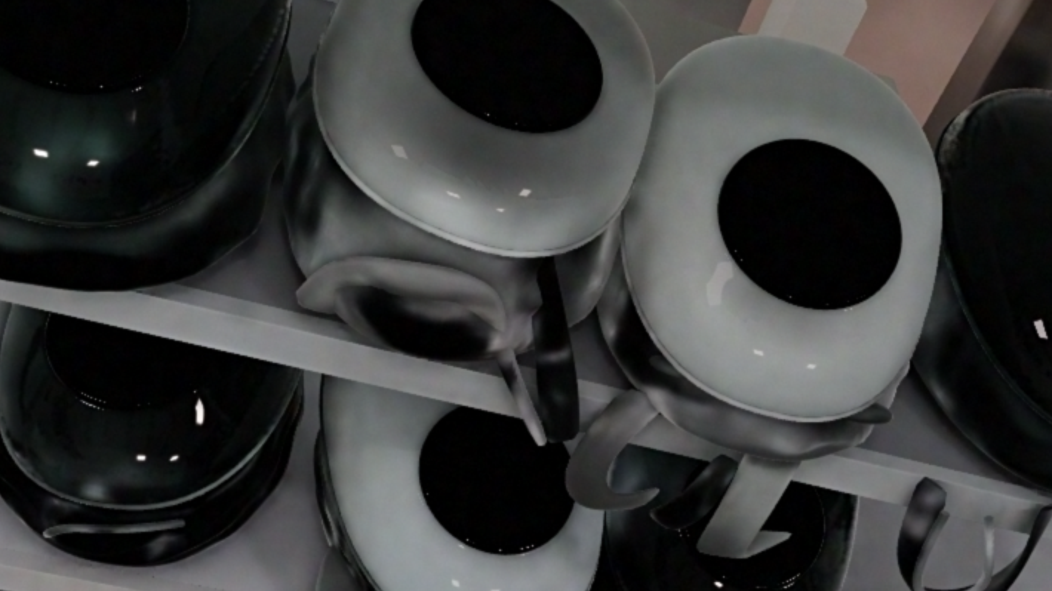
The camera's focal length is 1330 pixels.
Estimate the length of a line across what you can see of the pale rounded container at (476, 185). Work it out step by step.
Actual size ≈ 32.7 cm
Edge pixels: (283, 141), (620, 219)
Size in pixels = √((620 - 283)² + (219 - 141)²) = 346 px
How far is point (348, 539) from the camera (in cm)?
144.1
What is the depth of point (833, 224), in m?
1.221
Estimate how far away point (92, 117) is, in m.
1.047
